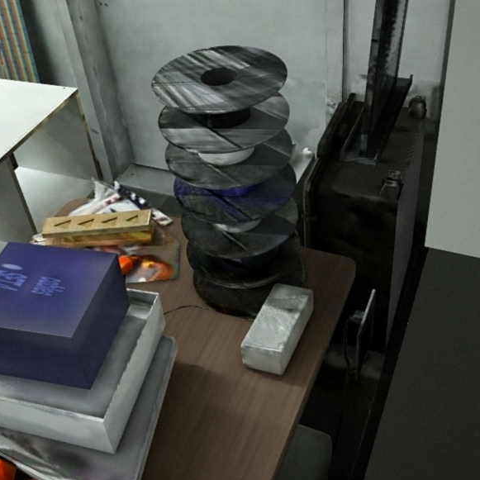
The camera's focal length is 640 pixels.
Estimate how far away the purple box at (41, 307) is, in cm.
86.8
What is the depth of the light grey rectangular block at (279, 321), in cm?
105.7
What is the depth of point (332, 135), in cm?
170.8
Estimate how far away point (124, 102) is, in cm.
256.6
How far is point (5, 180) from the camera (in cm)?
151.7
